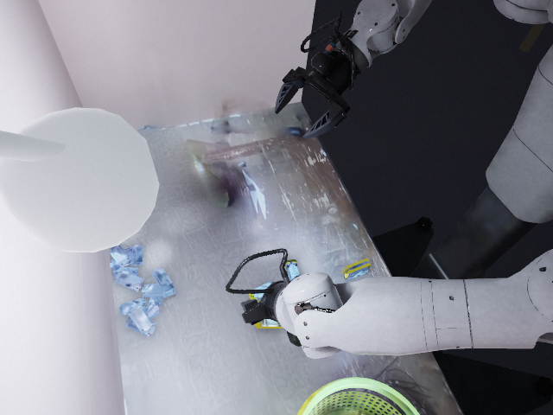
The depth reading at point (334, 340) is 50.3 cm.
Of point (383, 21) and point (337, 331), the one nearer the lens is point (337, 331).
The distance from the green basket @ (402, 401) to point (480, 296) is 31.1 cm.
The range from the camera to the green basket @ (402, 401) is 66.8 cm.
